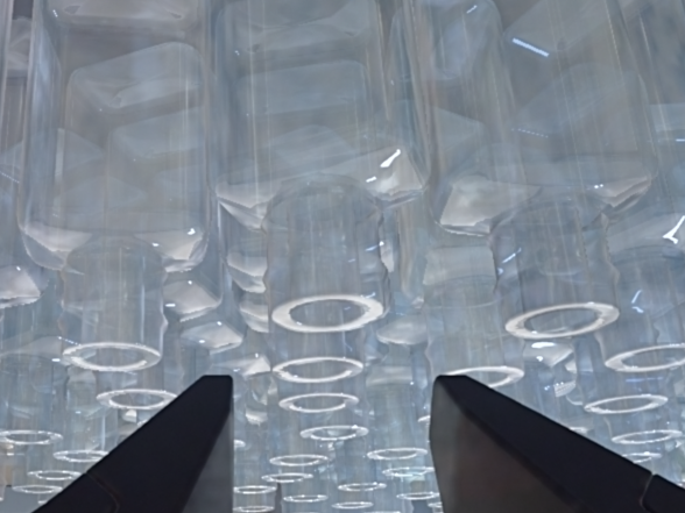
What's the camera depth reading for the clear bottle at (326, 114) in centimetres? 12.8
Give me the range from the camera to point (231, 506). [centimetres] 9.7
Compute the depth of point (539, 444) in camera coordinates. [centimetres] 8.5
